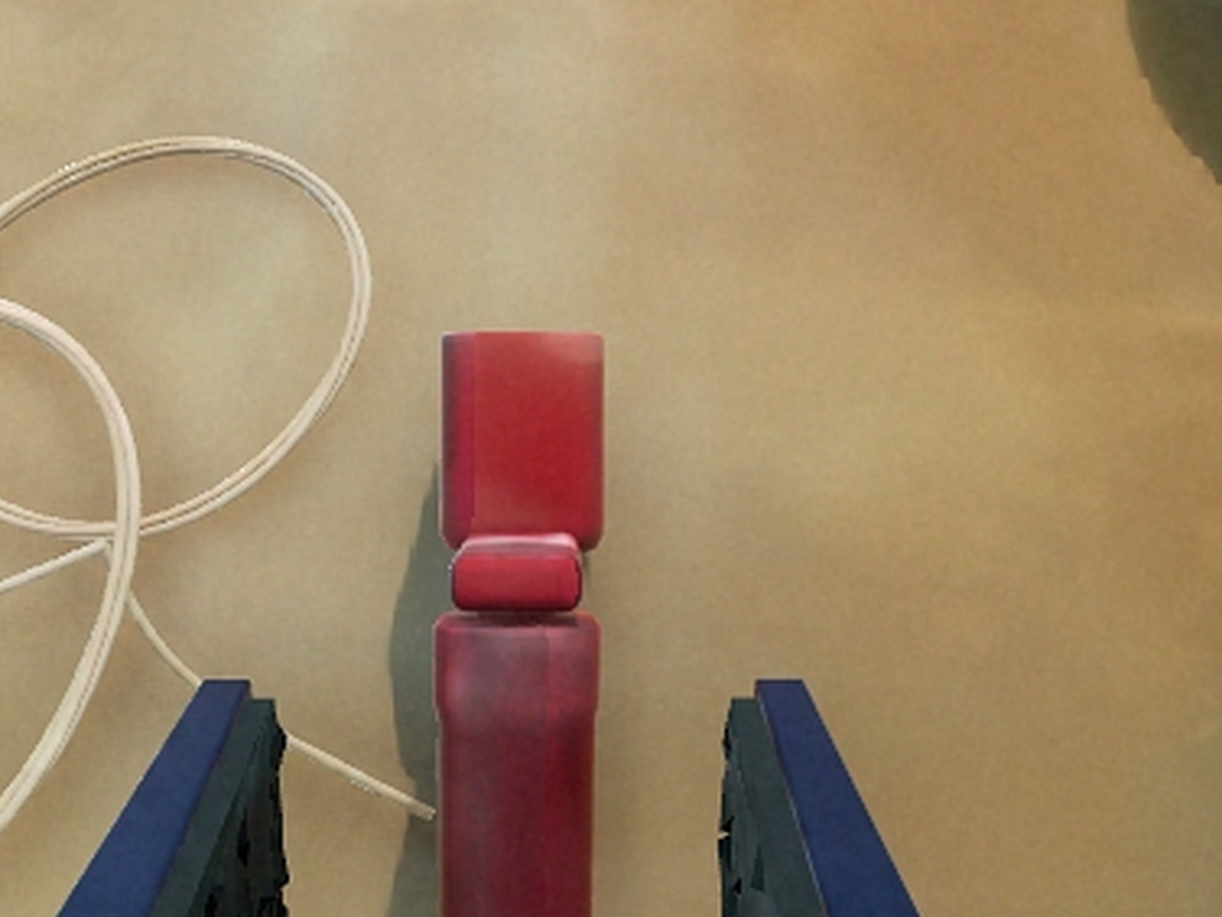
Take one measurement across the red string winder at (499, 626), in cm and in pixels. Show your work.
True size ~ 1.5 cm
Opposite edges: (432, 625), (601, 629)
Apparent size = sqrt((601 - 432)**2 + (629 - 625)**2) = 169 px
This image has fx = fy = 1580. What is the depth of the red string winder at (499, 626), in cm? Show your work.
Depth = focal length * true size / apparent size = 1580 * 1.5 / 169 = 14.0 cm
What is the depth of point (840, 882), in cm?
9.2
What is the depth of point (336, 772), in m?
0.168
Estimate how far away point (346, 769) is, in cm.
16.8
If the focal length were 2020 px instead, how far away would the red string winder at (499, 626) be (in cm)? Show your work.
Depth = focal length * true size / apparent size = 2020 * 1.5 / 169 = 17.9 cm
